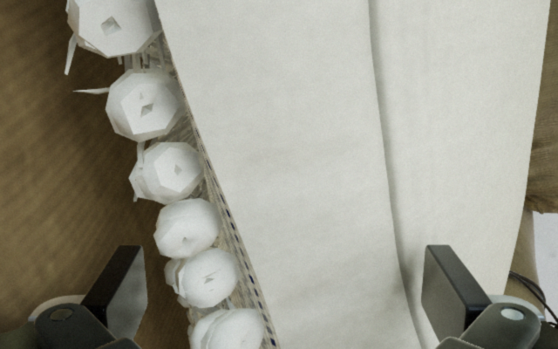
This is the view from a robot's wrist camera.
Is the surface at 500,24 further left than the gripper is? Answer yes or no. no
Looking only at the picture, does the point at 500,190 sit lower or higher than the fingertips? higher
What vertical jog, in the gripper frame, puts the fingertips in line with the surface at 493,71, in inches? up by 2.3in
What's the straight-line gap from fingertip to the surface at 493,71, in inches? 3.6in
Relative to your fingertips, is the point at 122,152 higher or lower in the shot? higher
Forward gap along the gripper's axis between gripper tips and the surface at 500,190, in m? 0.042m
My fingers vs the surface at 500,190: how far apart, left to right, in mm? right by 88mm
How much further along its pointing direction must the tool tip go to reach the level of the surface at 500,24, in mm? 10mm
